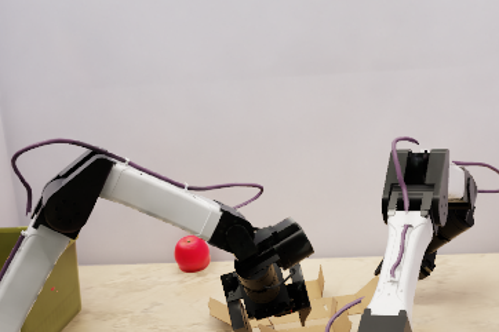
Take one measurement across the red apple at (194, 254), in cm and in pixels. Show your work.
True size ≈ 7.6 cm
Opposite edges: (174, 254), (209, 254)
Size in the image = 209 - 174 = 35 px
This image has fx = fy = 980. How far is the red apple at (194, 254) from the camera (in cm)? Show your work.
Distance from the camera = focal length · true size / size in the image = 980 · 7.6 / 35 = 212.8 cm
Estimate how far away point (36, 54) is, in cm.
210.8
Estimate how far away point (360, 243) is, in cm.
214.9
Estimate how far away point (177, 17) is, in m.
2.040
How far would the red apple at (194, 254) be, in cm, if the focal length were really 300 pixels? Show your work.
Distance from the camera = focal length · true size / size in the image = 300 · 7.6 / 35 = 65.1 cm
